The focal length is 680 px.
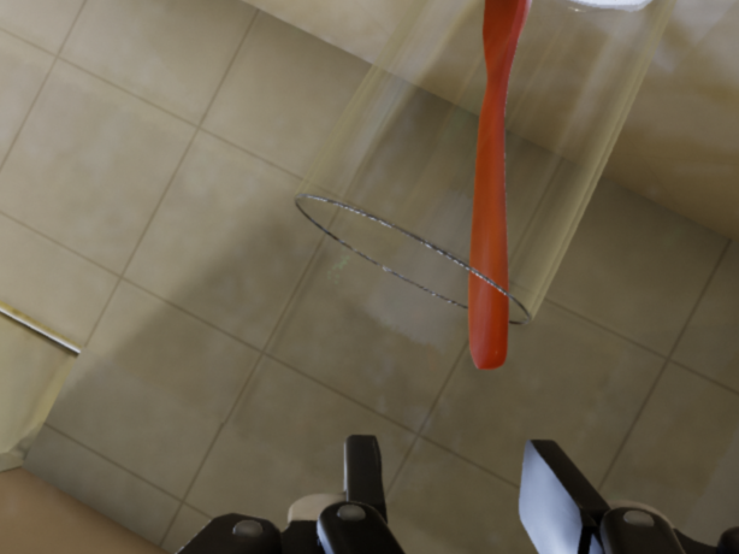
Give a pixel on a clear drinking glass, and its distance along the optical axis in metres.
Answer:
(485,59), 0.192 metres

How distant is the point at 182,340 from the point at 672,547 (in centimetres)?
35.6

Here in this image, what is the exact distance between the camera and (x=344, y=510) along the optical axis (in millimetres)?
118

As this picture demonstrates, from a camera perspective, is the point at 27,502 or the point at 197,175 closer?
the point at 27,502

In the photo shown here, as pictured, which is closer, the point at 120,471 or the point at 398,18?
the point at 398,18

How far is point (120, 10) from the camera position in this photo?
0.46 m

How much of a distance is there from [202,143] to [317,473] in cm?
22.3

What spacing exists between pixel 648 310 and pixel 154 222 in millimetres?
310

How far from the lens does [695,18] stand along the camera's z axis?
0.869 feet

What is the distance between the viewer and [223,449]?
41.5 cm

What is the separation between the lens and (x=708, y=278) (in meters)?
0.42

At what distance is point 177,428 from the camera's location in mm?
418

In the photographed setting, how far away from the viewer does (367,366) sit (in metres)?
0.42

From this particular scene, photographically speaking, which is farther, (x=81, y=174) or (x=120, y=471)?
(x=81, y=174)

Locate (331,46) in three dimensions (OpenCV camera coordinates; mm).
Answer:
(-26, -145, 447)

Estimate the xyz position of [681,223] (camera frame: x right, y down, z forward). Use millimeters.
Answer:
(184, -30, 422)

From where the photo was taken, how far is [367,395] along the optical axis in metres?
0.41

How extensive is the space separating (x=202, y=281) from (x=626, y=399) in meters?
0.27
